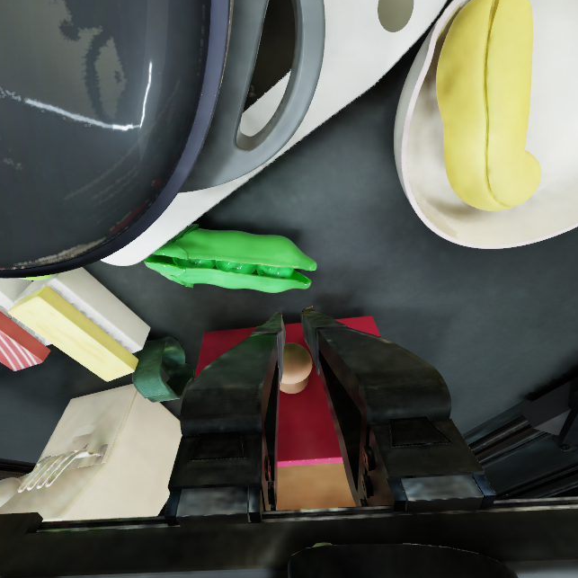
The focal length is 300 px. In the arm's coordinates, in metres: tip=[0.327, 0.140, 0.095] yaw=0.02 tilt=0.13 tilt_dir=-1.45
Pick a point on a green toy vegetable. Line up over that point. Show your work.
Green toy vegetable: pixel (221, 275)
Spot straight below the gripper: (288, 289)
Error right in the image ≈ -0.036 m
Error up in the image ≈ 0.014 m
Image right, in the arm's axes = (cos(yaw), sin(yaw)) = (cos(0.02), sin(0.02)) = (1.000, 0.020)
Image up, in the arm's axes = (-sin(yaw), cos(yaw)) = (-0.020, 1.000)
Move = error right × image right + error up × image up = -0.036 × (1.000, 0.020) + 0.014 × (-0.020, 1.000) = (-0.036, 0.013) m
New position = tip + move = (0.327, 0.140) + (-0.036, 0.013) = (0.291, 0.153) m
Length of the move = √((-0.036)² + 0.013²) = 0.038 m
Lined up before moving (within 0.02 m)? 0.038 ≥ 0.02, so no
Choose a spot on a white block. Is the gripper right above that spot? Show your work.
White block: pixel (91, 297)
Spot straight below the gripper: (288, 289)
Error right in the image ≈ -0.121 m
Error up in the image ≈ -0.003 m
Image right, in the arm's axes = (cos(yaw), sin(yaw)) = (cos(0.02), sin(0.02)) = (1.000, 0.020)
Image up, in the arm's axes = (-sin(yaw), cos(yaw)) = (-0.020, 1.000)
Move = error right × image right + error up × image up = -0.121 × (1.000, 0.020) + (-0.003) × (-0.020, 1.000) = (-0.121, -0.005) m
New position = tip + move = (0.327, 0.140) + (-0.121, -0.005) = (0.206, 0.135) m
Length of the move = √((-0.121)² + (-0.005)²) = 0.121 m
Lined up (within 0.02 m)? 0.121 ≥ 0.02, so no
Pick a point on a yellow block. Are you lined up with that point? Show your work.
Yellow block: pixel (105, 357)
Spot straight below the gripper: (288, 289)
Error right in the image ≈ -0.121 m
Error up in the image ≈ -0.038 m
Image right, in the arm's axes = (cos(yaw), sin(yaw)) = (cos(0.02), sin(0.02)) = (1.000, 0.020)
Image up, in the arm's axes = (-sin(yaw), cos(yaw)) = (-0.020, 1.000)
Move = error right × image right + error up × image up = -0.121 × (1.000, 0.020) + (-0.038) × (-0.020, 1.000) = (-0.120, -0.040) m
New position = tip + move = (0.327, 0.140) + (-0.120, -0.040) = (0.207, 0.100) m
Length of the move = √((-0.120)² + (-0.040)²) = 0.126 m
Lined up (within 0.02 m)? 0.126 ≥ 0.02, so no
